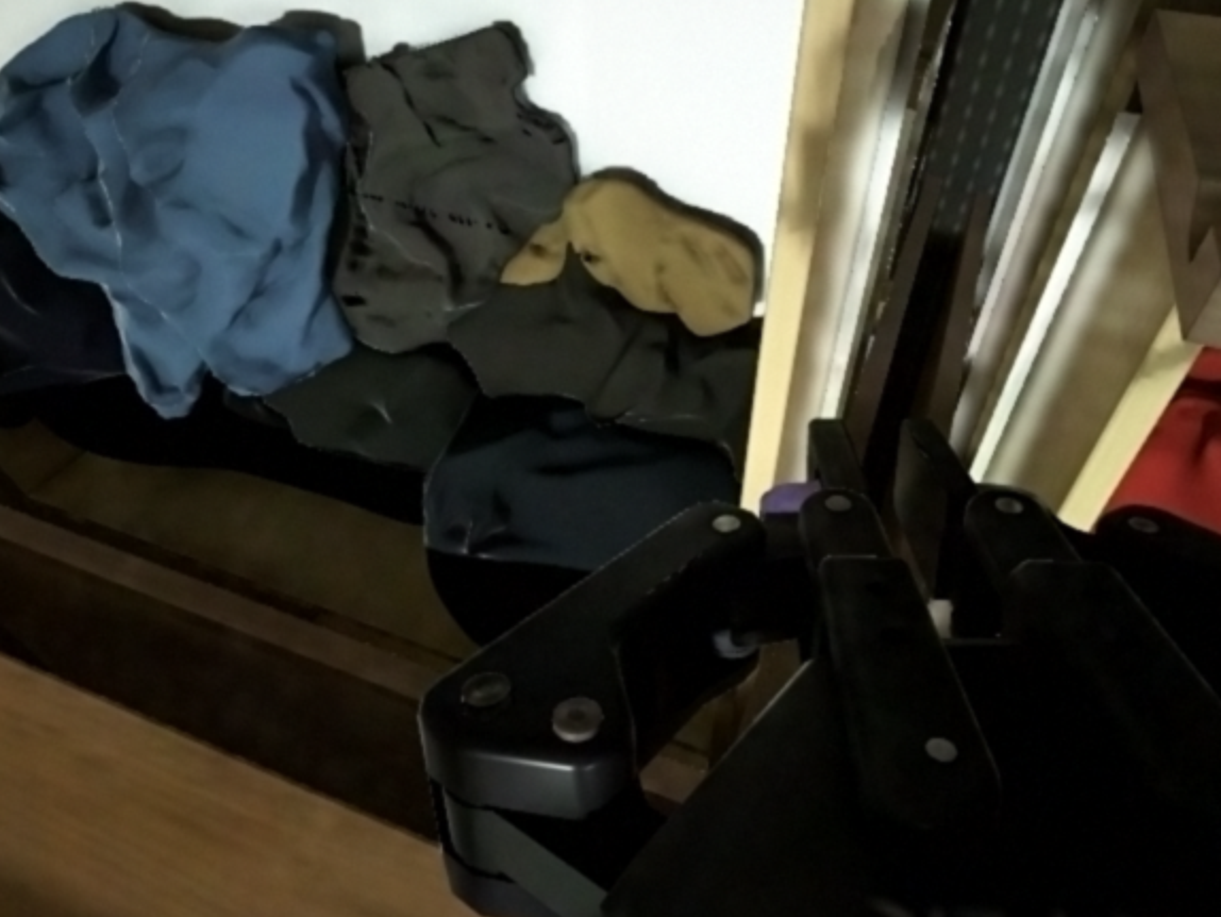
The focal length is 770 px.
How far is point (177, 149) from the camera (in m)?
0.378
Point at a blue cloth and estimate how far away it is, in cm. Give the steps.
Position in the image: (252, 194)
Edges: (77, 15), (348, 352)
Span in pixels = √((348 − 77)² + (352 − 15)²) = 432 px
Actual span ≈ 23.0 cm
Distance from the camera = focal length × actual span ÷ span in pixels = 770 × 23.0 ÷ 432 = 41.0 cm
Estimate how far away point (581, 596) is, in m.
0.100
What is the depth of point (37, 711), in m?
0.347
